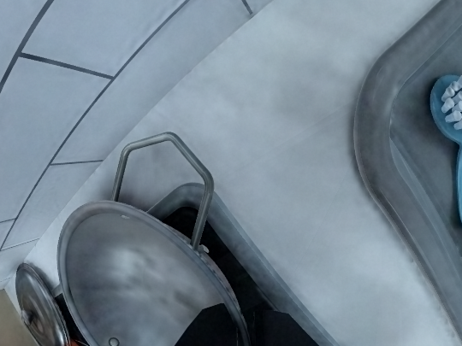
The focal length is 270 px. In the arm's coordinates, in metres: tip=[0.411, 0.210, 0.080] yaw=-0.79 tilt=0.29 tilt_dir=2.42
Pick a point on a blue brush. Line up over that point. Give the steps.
Blue brush: pixel (459, 125)
Going straight down, the gripper lands at: (253, 299)
Offset right in the picture: about 0.111 m
Offset up in the picture: about 0.078 m
Picture right, in the arm's axes = (cos(yaw), sin(yaw)) = (cos(-0.79), sin(-0.79)) = (0.704, -0.710)
Picture up, in the arm's axes = (-sin(yaw), cos(yaw)) = (0.710, 0.704)
Move = offset right * picture right + offset up * picture up = 0.111 * (0.704, -0.710) + 0.078 * (0.710, 0.704) = (0.134, -0.024) m
New position = tip + move = (0.411, 0.210) + (0.134, -0.024) = (0.545, 0.186) m
Length of the move = sqrt(0.134^2 + (-0.024)^2) = 0.136 m
Already lined up (within 0.02 m)? 0.136 >= 0.02, so no
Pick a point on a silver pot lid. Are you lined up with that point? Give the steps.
Silver pot lid: pixel (53, 324)
Going straight down, the gripper lands at: (253, 299)
Offset right in the picture: about -0.144 m
Offset up in the picture: about -0.069 m
Picture right, in the arm's axes = (cos(yaw), sin(yaw)) = (cos(-0.79), sin(-0.79)) = (0.704, -0.710)
Picture up, in the arm's axes = (-sin(yaw), cos(yaw)) = (0.710, 0.704)
Move = offset right * picture right + offset up * picture up = -0.144 * (0.704, -0.710) + (-0.069) * (0.710, 0.704) = (-0.150, 0.054) m
New position = tip + move = (0.411, 0.210) + (-0.150, 0.054) = (0.261, 0.264) m
Length of the move = sqrt((-0.150)^2 + 0.054^2) = 0.159 m
Lined up (within 0.02 m)? 0.159 >= 0.02, so no
